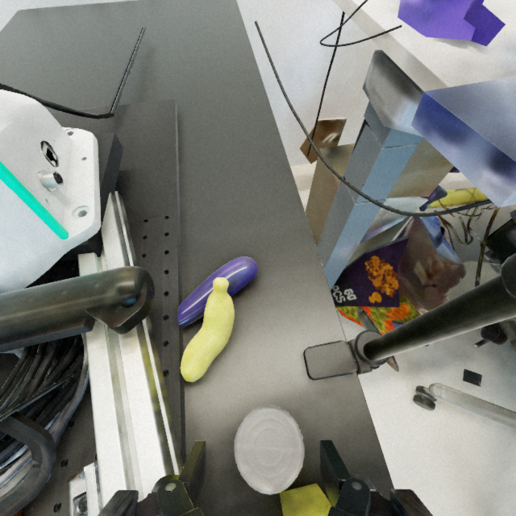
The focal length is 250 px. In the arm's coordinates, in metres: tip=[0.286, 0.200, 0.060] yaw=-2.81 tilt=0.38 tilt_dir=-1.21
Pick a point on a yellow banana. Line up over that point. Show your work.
Yellow banana: pixel (192, 359)
Where the gripper would land: (262, 441)
Gap right in the image ≈ -0.059 m
Gap up in the image ≈ 0.059 m
Image right, in the arm's axes = (cos(yaw), sin(yaw)) = (cos(-2.81), sin(-2.81)) = (-0.946, -0.326)
Image up, in the arm's axes = (-sin(yaw), cos(yaw)) = (0.326, -0.946)
Move = gap right × image right + gap up × image up = -0.059 × (-0.946, -0.326) + 0.059 × (0.326, -0.946) = (0.075, -0.037) m
Target = tip + move = (0.286, 0.200) + (0.075, -0.037) = (0.361, 0.163) m
Distance to move = √(0.075² + (-0.037)²) = 0.084 m
Lined up to begin with (within 0.02 m)? 0.084 ≥ 0.02, so no
